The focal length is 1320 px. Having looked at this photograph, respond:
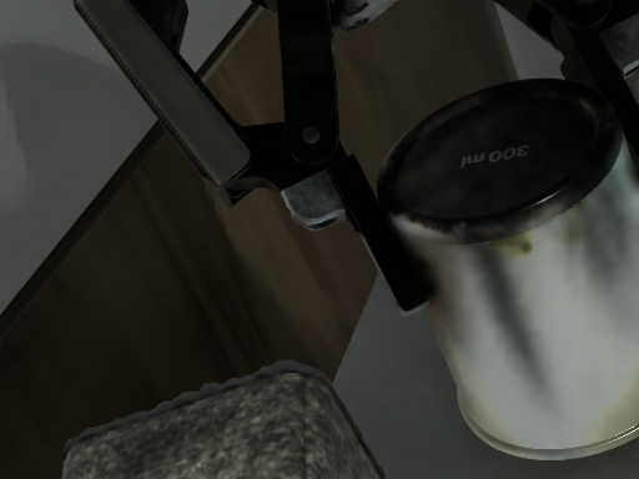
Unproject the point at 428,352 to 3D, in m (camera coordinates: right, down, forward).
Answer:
(0.034, 0.035, 0.414)

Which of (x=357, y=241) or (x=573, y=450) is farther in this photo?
(x=357, y=241)

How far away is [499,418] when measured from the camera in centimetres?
31.5

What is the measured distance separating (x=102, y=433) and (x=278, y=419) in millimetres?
36

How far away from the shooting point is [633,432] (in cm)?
30.8

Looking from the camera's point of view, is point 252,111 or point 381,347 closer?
point 381,347

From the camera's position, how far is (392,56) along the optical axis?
40.86 inches

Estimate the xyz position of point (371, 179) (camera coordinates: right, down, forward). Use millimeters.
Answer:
(40, -46, 1011)

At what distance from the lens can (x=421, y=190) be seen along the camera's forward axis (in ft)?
0.977

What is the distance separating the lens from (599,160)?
0.914 feet

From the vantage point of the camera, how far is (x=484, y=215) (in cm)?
27.7

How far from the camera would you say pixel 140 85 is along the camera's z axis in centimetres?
29.9

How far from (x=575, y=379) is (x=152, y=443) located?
0.373 ft

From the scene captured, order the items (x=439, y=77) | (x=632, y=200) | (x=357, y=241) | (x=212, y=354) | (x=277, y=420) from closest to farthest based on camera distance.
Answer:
(x=277, y=420) → (x=632, y=200) → (x=212, y=354) → (x=357, y=241) → (x=439, y=77)

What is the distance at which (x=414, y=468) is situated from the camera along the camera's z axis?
1.239ft

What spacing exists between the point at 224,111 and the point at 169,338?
517 millimetres

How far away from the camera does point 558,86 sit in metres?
0.306

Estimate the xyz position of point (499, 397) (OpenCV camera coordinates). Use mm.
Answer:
(42, 37, 309)

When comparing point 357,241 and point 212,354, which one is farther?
point 357,241

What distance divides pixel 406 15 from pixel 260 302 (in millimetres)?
300

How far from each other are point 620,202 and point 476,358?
4.9cm

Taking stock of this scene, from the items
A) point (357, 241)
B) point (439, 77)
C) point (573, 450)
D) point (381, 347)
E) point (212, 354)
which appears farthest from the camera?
point (439, 77)

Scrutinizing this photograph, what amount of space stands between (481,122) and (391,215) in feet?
0.118
